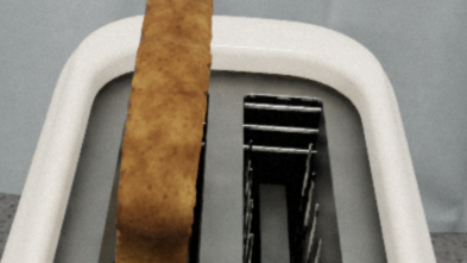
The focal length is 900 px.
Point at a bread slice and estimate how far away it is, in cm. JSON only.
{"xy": [178, 38], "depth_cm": 21.7}
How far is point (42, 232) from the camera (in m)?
0.243
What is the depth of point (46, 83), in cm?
47.1
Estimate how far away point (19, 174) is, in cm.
49.8
